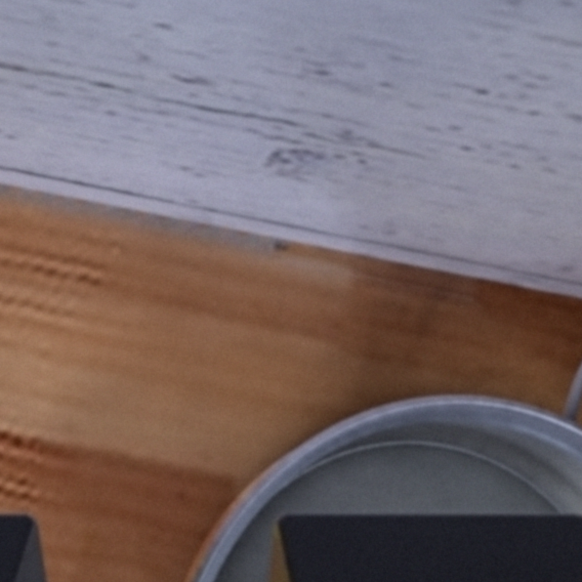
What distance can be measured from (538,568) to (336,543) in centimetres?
1.0

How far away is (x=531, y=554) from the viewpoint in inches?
1.95

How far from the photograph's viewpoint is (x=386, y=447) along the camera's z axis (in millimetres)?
183

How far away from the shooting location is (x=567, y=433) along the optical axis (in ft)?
0.55

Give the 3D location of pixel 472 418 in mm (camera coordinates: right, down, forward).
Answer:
(31, 22, 167)

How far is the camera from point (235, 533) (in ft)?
0.50

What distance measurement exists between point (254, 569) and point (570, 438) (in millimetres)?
61

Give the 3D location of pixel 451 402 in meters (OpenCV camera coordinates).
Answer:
(0.027, 0.019, 0.162)

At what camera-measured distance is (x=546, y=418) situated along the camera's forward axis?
166 mm

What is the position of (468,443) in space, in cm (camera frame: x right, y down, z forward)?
(3.4, 3.0, 18.6)

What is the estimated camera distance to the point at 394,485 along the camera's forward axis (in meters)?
0.18

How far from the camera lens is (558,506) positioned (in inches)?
7.48

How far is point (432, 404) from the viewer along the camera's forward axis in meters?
0.16

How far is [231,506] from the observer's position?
0.17 m
